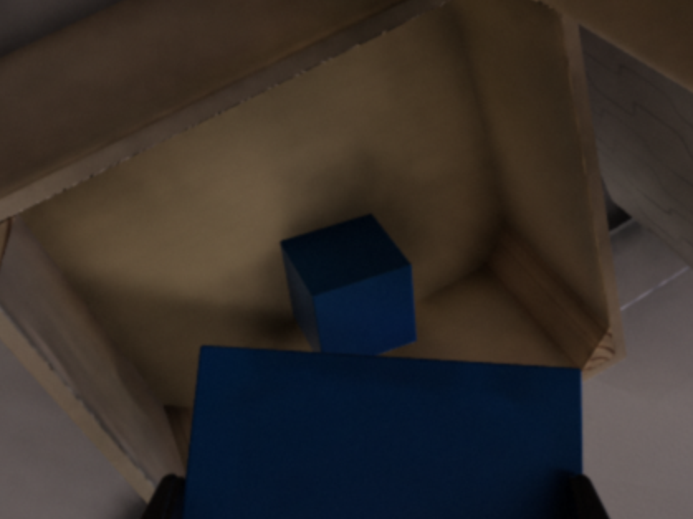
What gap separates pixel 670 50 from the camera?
7.4 cm

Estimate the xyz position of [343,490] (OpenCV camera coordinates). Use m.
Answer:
(0.000, 0.034, 0.127)

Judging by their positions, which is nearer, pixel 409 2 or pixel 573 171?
pixel 409 2

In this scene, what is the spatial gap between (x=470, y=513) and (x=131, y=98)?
3.84 inches

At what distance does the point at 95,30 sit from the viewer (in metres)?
0.20

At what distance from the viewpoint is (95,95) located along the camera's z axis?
0.17m

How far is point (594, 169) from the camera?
202 millimetres

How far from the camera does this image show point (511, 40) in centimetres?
20.4

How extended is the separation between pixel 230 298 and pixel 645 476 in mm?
158

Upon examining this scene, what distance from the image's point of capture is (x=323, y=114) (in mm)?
235

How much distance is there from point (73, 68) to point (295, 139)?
6.7 cm

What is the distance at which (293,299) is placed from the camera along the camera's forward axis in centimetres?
25.9

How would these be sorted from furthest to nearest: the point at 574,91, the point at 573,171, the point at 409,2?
1. the point at 573,171
2. the point at 574,91
3. the point at 409,2

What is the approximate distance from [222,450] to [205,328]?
134 mm

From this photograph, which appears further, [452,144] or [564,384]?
[452,144]

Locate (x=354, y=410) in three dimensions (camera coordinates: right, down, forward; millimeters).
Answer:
(1, 23, 130)

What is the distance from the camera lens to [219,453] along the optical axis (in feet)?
0.42
